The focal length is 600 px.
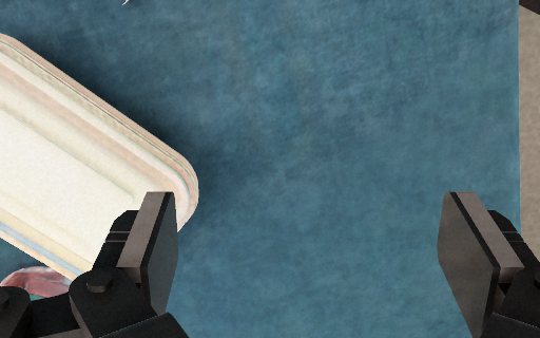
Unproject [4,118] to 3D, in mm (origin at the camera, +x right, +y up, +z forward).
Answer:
(-169, 32, 382)

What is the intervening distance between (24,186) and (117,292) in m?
0.316

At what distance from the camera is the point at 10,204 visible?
410mm

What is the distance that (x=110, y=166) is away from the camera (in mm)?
398

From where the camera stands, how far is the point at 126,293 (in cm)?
11.6

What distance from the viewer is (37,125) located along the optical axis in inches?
15.17

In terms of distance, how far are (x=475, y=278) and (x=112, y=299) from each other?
0.262ft

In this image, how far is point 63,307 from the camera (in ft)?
0.393

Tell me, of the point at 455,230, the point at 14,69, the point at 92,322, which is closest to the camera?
the point at 92,322

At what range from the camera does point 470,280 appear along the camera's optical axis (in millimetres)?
139

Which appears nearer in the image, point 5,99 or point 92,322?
point 92,322

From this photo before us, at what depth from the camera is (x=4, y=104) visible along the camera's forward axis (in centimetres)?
37.9

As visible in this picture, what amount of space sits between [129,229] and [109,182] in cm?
26.5

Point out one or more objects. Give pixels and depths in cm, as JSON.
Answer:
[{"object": "cream lidded food container", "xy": [46, 67], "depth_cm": 37.6}]

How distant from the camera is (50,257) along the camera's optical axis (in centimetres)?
42.7

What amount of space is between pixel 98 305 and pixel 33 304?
0.018m

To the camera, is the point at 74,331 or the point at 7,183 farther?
the point at 7,183

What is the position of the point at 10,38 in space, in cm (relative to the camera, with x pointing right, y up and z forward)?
(-16.2, 8.1, 37.4)
